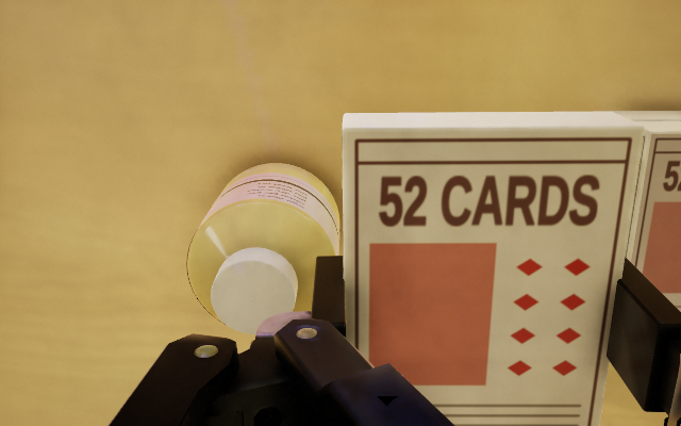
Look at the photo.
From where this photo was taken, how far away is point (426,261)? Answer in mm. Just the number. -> 146
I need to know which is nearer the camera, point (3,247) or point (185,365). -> point (185,365)
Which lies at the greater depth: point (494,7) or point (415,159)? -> point (494,7)
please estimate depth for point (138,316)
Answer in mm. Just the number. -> 298
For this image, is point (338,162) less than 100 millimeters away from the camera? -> no
